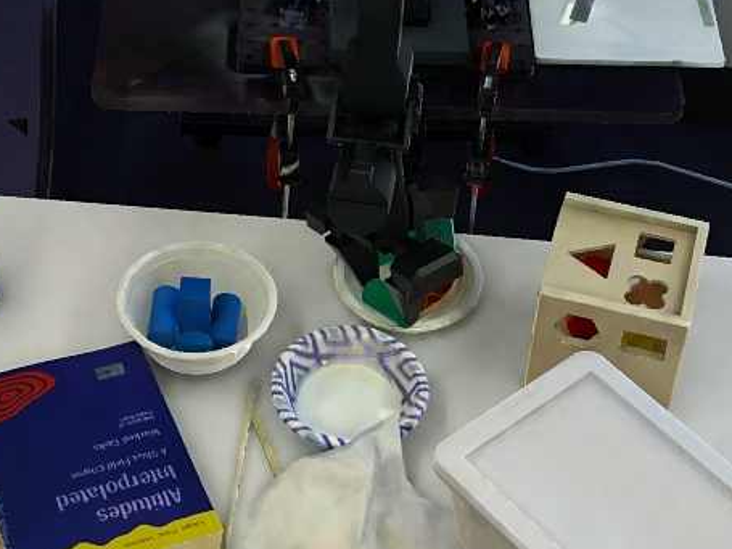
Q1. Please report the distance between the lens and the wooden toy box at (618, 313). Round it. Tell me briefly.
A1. The depth is 1.8 meters.

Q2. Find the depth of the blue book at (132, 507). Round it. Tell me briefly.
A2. Looks like 1.7 meters.

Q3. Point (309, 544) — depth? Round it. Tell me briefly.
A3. Looks like 1.7 meters.

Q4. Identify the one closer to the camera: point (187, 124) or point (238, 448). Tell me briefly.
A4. The closer one is point (238, 448).

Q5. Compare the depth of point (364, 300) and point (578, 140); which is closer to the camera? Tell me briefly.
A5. Point (364, 300) is closest.

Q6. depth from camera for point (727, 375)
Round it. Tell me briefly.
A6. The camera is 1.9 meters from point (727, 375).

